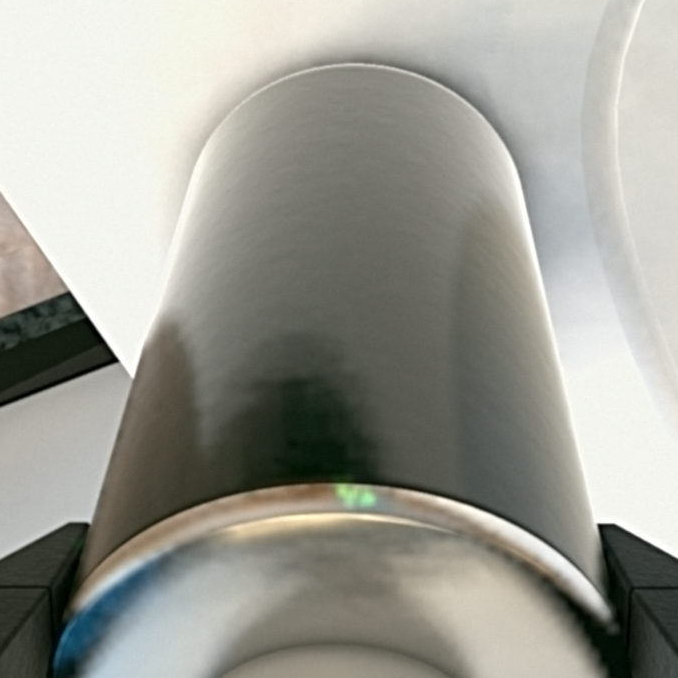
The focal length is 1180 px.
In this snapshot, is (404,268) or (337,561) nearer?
(337,561)

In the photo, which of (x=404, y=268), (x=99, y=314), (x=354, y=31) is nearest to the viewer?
(x=404, y=268)

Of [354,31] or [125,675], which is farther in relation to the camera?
[354,31]

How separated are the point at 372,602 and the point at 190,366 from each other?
0.040 m

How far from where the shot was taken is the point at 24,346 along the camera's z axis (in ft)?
4.016

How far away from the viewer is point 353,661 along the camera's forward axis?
4.68 inches

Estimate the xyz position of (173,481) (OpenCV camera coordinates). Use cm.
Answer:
(-1.7, 1.5, 12.5)

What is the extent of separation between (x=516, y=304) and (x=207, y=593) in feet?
0.210

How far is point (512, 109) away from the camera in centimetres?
22.0

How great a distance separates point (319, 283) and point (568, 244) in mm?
101

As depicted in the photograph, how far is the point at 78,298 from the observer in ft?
0.798

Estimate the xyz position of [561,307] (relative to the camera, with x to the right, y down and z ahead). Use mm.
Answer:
(46, -7, 244)

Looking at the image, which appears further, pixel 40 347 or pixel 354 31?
pixel 40 347

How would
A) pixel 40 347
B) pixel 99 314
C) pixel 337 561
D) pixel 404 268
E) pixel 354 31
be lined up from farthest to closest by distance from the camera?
pixel 40 347 > pixel 99 314 > pixel 354 31 > pixel 404 268 > pixel 337 561

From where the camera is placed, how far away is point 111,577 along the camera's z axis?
0.395 ft

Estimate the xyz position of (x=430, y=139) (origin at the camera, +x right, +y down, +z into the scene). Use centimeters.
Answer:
(1.5, -3.2, 18.8)

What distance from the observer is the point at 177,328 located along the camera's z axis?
155 mm

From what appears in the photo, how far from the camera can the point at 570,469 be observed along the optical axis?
140 mm

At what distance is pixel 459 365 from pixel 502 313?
0.064ft

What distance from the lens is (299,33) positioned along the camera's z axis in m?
0.212

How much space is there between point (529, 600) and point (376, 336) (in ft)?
0.117

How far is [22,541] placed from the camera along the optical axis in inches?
37.60

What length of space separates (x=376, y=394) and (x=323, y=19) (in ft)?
0.340
